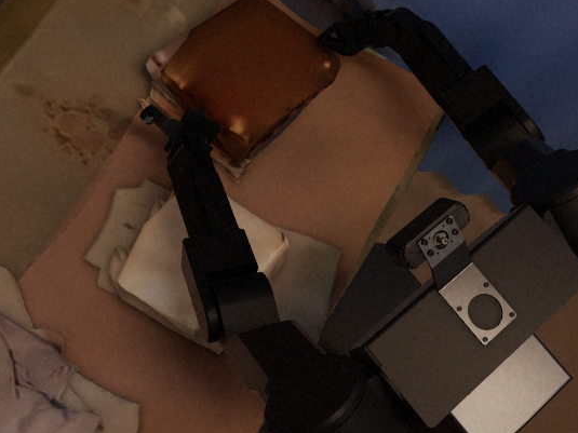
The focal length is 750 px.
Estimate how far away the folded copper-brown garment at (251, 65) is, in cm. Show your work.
True size ≈ 27.6 cm
Edge pixels: (203, 110), (299, 23)
Apparent size = √((299 − 203)² + (110 − 23)²) = 130 px
Depth = focal length × true size / apparent size = 750 × 27.6 / 130 = 159.2 cm
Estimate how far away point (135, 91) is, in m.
1.590
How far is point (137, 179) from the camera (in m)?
1.536
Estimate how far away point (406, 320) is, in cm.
81.7
